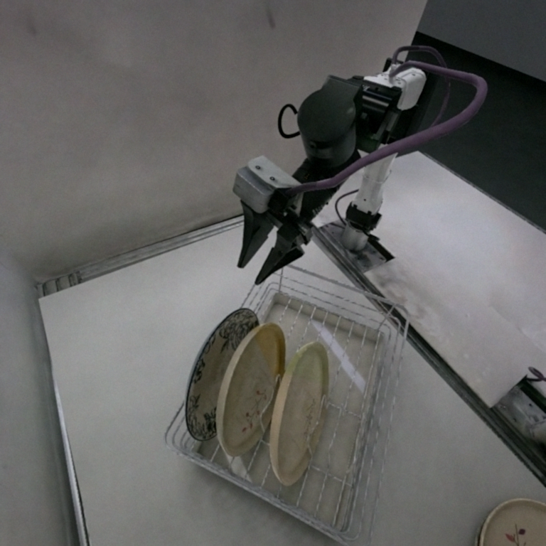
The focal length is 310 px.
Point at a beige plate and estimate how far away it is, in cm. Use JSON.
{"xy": [298, 398], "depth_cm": 48.2}
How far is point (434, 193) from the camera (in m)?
1.135
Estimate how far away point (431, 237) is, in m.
0.981
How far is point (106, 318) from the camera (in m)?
0.731
